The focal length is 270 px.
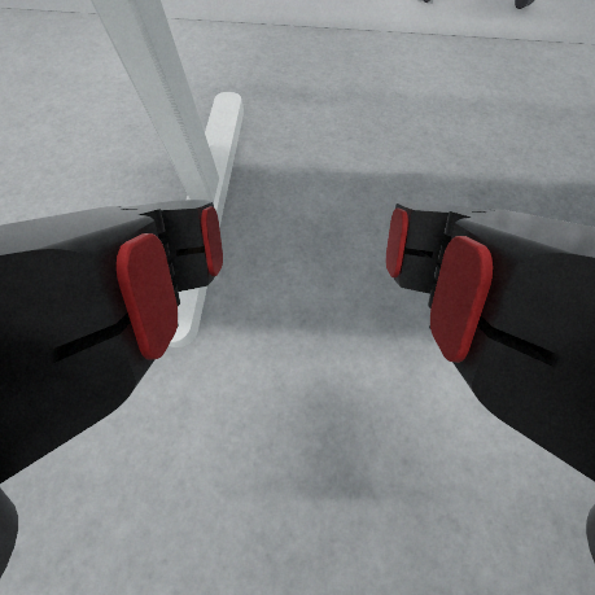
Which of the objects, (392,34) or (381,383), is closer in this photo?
(381,383)

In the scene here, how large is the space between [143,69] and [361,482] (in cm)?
64.8

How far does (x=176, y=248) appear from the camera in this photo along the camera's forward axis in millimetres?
125

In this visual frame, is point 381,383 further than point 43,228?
Yes

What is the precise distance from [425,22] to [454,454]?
1.32 metres

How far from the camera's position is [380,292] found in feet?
1.73

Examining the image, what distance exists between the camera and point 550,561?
0.35 m

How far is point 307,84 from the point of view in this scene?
799 mm

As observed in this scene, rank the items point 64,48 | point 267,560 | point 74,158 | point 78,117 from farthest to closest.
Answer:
point 64,48 → point 78,117 → point 74,158 → point 267,560

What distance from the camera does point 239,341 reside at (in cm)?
48.7

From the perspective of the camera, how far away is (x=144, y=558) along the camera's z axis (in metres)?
0.36

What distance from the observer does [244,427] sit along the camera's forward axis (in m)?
0.43

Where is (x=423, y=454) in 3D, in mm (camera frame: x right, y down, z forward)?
(202, 254, 410)

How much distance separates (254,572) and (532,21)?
1.72 meters

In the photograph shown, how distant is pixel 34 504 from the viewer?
389mm

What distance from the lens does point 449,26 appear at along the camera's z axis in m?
0.94

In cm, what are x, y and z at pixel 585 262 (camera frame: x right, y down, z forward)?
(5.0, -0.6, 4.5)

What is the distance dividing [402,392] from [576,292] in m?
0.46

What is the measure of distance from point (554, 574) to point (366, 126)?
938 millimetres

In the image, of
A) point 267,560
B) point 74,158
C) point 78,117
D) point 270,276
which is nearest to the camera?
point 267,560

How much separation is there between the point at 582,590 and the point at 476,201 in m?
0.69

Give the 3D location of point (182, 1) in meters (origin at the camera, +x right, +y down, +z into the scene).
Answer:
(-0.397, -1.022, 0.985)

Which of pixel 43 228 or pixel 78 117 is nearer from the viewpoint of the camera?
pixel 43 228
